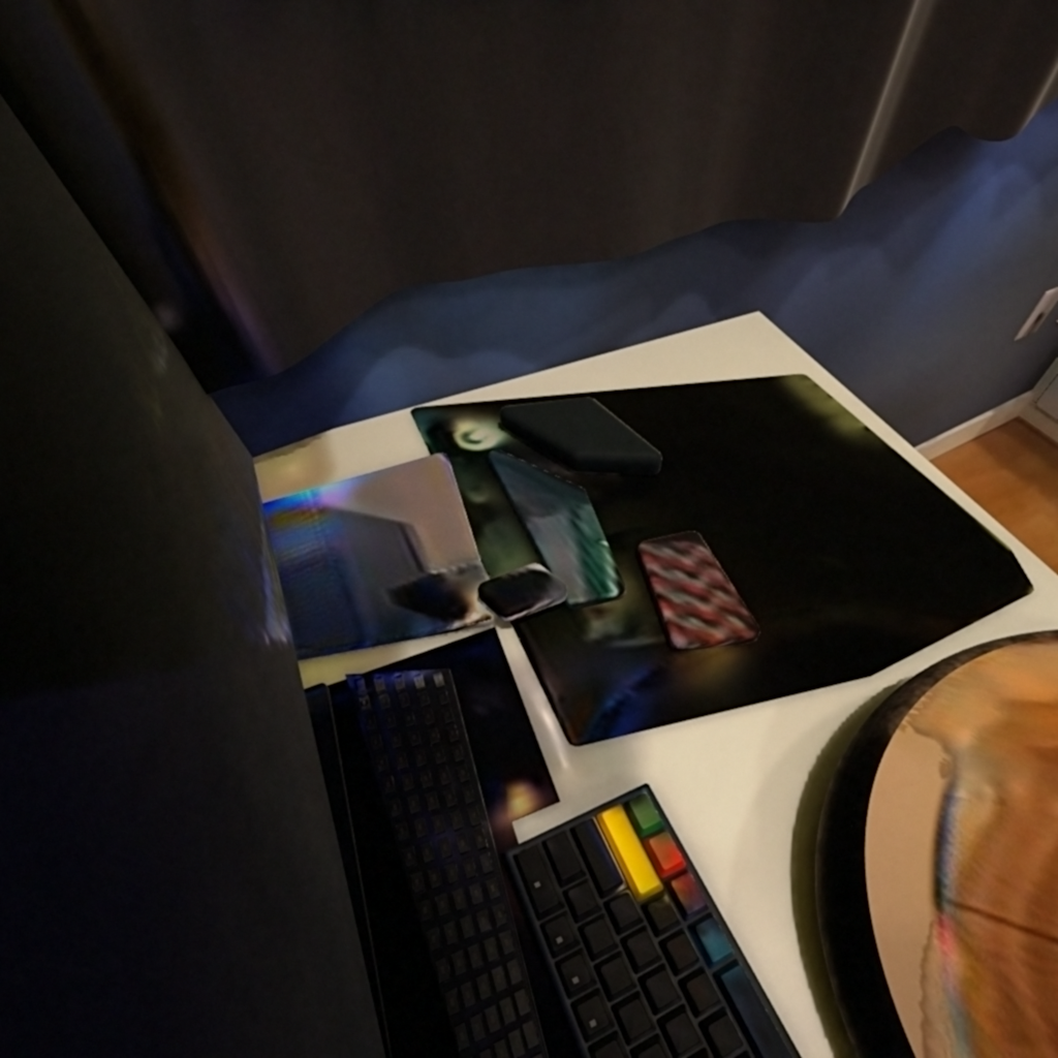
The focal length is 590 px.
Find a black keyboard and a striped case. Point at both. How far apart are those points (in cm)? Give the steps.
Black keyboard: pixel (632, 942), depth ≈ 32.3 cm
Striped case: pixel (696, 605), depth ≈ 46.7 cm
Difference in the image plane ≈ 18.3 cm
Depth difference = 46.7 - 32.3 = 14.4 cm
Straight-line distance = √(difference in the image plane² + depth difference²) = √(18.3² + 14.4²) = 23.3 cm
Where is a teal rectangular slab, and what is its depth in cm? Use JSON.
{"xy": [588, 571], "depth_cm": 49.5}
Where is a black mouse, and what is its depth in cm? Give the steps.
Location: (522, 591)
Edge pixels: (486, 605), (557, 578)
Apparent size = √((557 - 486)² + (605 - 578)²) = 76 px
Actual size ≈ 6.2 cm
Depth = focal length · actual size / apparent size = 590 · 6.2 / 76 = 48.1 cm
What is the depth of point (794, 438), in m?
0.594
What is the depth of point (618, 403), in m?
0.643
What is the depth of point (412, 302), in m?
0.587
